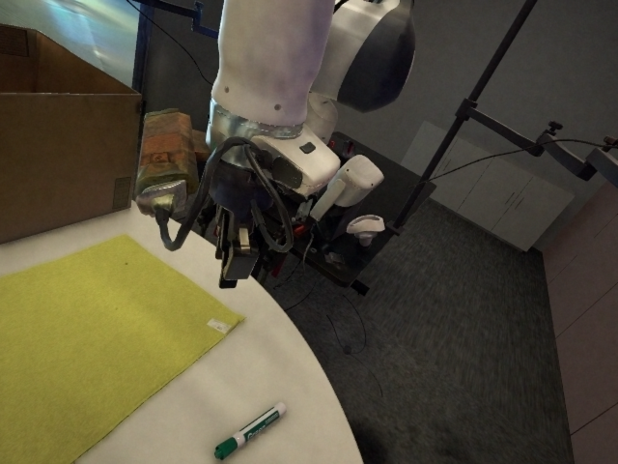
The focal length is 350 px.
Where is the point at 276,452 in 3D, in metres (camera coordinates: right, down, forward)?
(-0.046, 0.312, 0.496)

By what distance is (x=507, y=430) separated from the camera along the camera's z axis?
164.9cm

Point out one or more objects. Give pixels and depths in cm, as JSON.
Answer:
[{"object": "green marker", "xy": [270, 416], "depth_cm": 51.6}]

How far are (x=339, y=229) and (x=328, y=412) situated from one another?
0.47 m

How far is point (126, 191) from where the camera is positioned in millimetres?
771

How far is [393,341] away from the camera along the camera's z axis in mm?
1860

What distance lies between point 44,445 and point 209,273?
378mm

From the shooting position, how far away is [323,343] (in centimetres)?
166.9

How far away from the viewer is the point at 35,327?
0.51 meters

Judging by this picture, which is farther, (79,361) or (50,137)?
(50,137)

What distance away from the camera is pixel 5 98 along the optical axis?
0.50 metres

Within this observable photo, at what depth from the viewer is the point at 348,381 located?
5.068 ft

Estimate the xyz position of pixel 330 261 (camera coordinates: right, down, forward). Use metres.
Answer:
(0.053, 0.072, 0.854)

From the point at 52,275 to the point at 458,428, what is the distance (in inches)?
65.47

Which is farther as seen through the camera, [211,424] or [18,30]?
[18,30]

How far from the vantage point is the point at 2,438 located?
398mm

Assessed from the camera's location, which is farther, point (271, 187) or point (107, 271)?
point (107, 271)

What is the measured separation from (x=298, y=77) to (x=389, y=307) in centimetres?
195.9
